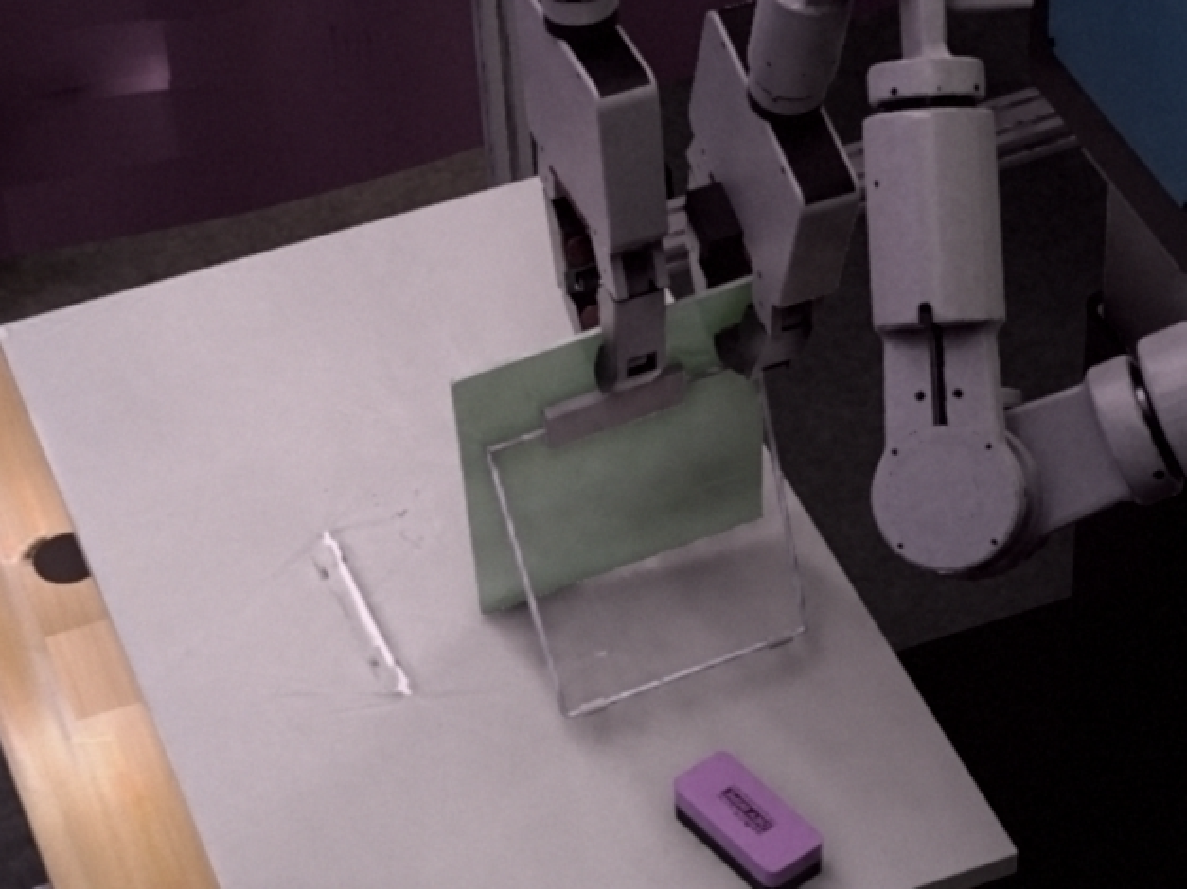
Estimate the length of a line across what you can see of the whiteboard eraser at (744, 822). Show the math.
Actual size ≈ 11.2 cm
Edges: (687, 770), (808, 881)
Size in the image = √((808 − 687)² + (881 − 770)²) = 164 px
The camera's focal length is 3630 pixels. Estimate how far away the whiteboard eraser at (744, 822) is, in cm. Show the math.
Distance = focal length × actual size ÷ size in the image = 3630 × 11.2 ÷ 164 = 247.9 cm
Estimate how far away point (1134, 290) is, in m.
2.497
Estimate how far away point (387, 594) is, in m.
2.625
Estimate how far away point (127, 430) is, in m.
2.776
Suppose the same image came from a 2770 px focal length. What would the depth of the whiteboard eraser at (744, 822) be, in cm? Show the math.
Distance = focal length × actual size ÷ size in the image = 2770 × 11.2 ÷ 164 = 189.2 cm
